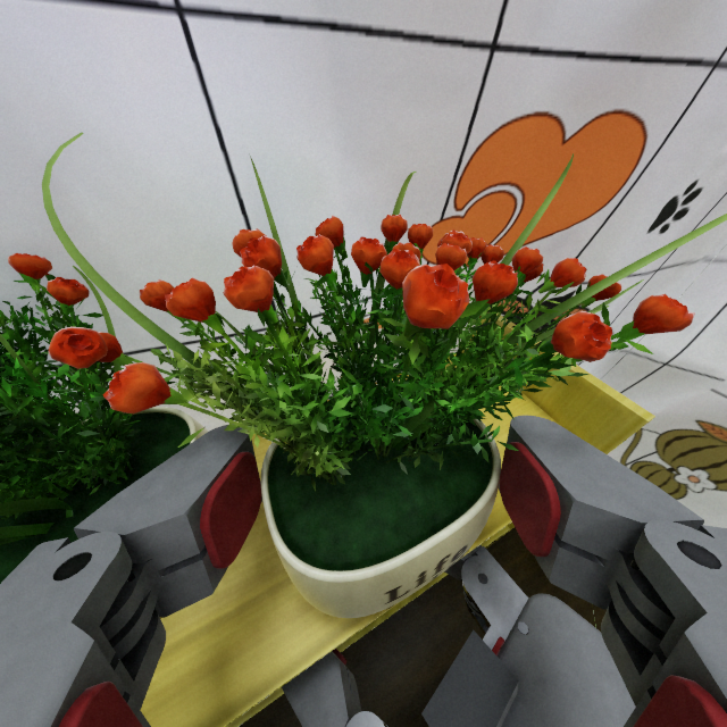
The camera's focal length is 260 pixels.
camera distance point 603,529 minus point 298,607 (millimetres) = -65
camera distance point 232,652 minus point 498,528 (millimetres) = -38
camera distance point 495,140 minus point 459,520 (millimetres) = 34
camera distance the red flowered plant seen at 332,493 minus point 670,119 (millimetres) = -27
